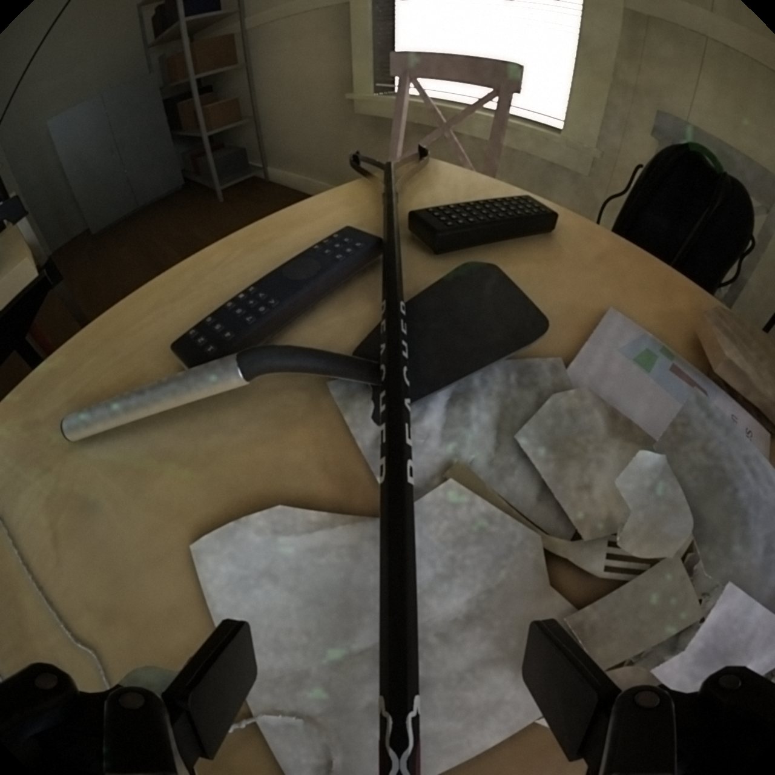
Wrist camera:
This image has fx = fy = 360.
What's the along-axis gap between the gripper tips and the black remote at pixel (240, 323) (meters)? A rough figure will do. The black remote at pixel (240, 323) is 0.13 meters ahead.
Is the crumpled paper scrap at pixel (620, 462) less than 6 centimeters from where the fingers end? No
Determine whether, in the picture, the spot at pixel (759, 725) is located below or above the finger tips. The spot at pixel (759, 725) appears below the finger tips in the picture.
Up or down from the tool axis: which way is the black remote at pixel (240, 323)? In the end effector's frame, pointing straight at the black remote at pixel (240, 323) requires the gripper to move up.
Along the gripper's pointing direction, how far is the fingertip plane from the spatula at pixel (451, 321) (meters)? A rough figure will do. 0.13 meters along the approach axis.
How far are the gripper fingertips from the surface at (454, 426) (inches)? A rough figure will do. About 5 inches from the surface at (454, 426).
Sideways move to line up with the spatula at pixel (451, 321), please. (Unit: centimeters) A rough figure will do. 4 centimeters right, roughly.
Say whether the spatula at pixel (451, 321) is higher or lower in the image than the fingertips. The spatula at pixel (451, 321) is higher in the image.
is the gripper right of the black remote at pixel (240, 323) Yes
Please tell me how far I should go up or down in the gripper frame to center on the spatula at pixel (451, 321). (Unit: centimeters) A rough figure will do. The gripper's vertical error to the spatula at pixel (451, 321), expressed in its own frame, is 13 centimeters up.
